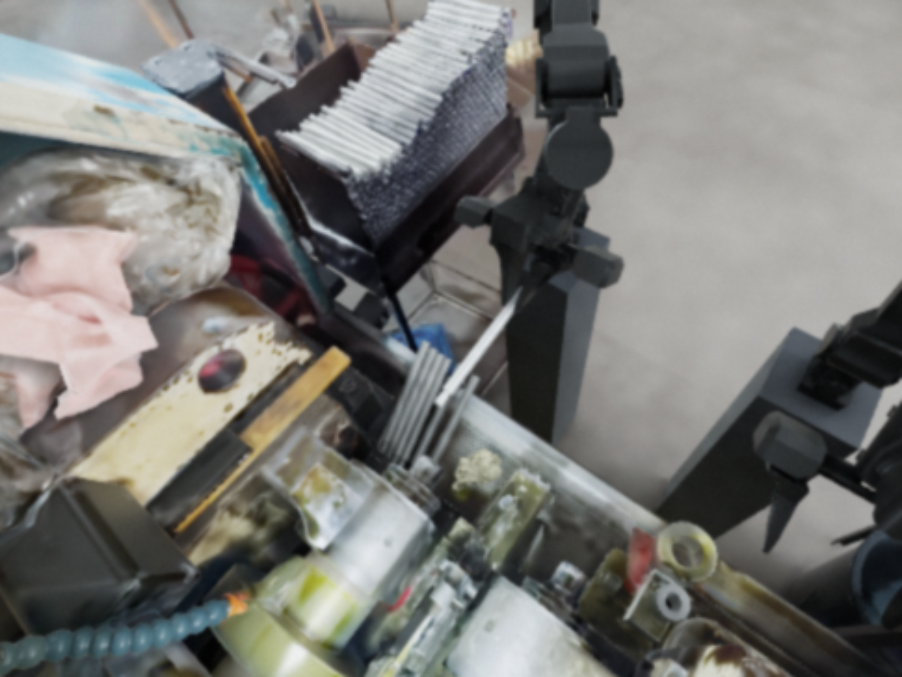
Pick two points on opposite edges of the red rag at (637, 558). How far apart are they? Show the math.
Physical size ≈ 6.2 cm
Edge pixels: (633, 585), (643, 530)
Size in pixels = √((643 − 633)² + (585 − 530)²) = 56 px
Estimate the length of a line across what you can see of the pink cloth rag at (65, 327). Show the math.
Physical size ≈ 12.0 cm
Edge pixels: (15, 266), (118, 392)
Size in pixels = √((118 − 15)² + (392 − 266)²) = 163 px
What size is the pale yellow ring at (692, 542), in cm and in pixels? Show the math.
Physical size ≈ 6.6 cm
Edge pixels: (665, 574), (706, 533)
Size in pixels = √((706 − 665)² + (574 − 533)²) = 58 px
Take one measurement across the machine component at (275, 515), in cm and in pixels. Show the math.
Physical size ≈ 21.0 cm
Edge pixels: (206, 446), (369, 609)
Size in pixels = √((369 − 206)² + (609 − 446)²) = 231 px
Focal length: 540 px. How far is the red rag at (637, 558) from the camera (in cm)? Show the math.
Depth = focal length × physical size ÷ size in pixels = 540 × 6.2 ÷ 56 = 59.8 cm
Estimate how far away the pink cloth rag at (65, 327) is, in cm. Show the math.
Depth = focal length × physical size ÷ size in pixels = 540 × 12.0 ÷ 163 = 39.8 cm
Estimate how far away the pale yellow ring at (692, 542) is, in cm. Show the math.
Depth = focal length × physical size ÷ size in pixels = 540 × 6.6 ÷ 58 = 61.4 cm
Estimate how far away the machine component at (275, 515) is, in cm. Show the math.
Depth = focal length × physical size ÷ size in pixels = 540 × 21.0 ÷ 231 = 49.1 cm
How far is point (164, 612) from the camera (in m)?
0.392
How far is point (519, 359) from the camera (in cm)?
123.8
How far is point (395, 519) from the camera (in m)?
0.478
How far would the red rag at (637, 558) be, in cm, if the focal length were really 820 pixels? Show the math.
Depth = focal length × physical size ÷ size in pixels = 820 × 6.2 ÷ 56 = 90.8 cm
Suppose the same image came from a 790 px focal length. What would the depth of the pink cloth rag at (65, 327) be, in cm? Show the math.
Depth = focal length × physical size ÷ size in pixels = 790 × 12.0 ÷ 163 = 58.2 cm
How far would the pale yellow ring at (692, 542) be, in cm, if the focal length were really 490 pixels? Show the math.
Depth = focal length × physical size ÷ size in pixels = 490 × 6.6 ÷ 58 = 55.8 cm
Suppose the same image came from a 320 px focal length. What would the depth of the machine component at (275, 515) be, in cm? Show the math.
Depth = focal length × physical size ÷ size in pixels = 320 × 21.0 ÷ 231 = 29.1 cm
